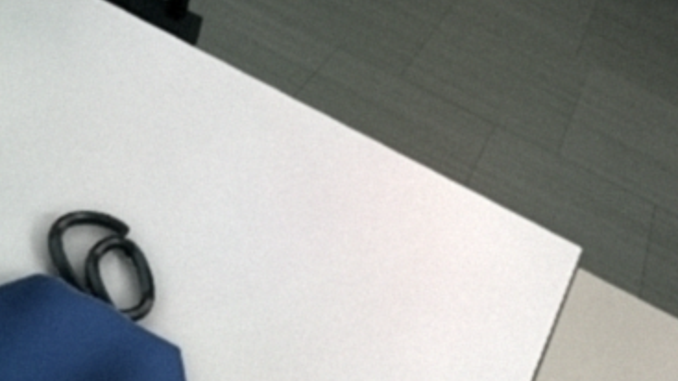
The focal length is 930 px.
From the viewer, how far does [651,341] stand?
68.0 cm

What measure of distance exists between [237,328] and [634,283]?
5.139 ft

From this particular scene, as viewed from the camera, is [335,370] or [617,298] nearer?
[335,370]

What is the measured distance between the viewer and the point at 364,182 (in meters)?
0.71

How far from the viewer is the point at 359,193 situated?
2.297 feet

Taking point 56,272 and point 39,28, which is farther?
point 39,28

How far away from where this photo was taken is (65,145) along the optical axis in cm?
64.4

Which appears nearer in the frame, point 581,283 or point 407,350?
point 407,350

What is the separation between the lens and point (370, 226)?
2.216 feet

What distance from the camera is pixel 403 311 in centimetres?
62.1

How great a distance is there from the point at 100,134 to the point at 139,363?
0.699 feet

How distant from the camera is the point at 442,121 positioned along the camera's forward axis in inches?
87.08

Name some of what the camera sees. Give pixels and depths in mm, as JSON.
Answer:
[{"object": "scissors", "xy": [85, 219], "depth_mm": 588}]

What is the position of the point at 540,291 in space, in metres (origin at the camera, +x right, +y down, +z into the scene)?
(0.149, 0.074, 0.679)

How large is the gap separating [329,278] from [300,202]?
0.07 metres

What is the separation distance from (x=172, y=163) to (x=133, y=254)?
10.4 centimetres

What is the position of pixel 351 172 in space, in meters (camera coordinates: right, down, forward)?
(0.010, -0.013, 0.716)

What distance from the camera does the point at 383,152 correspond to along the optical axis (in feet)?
2.45
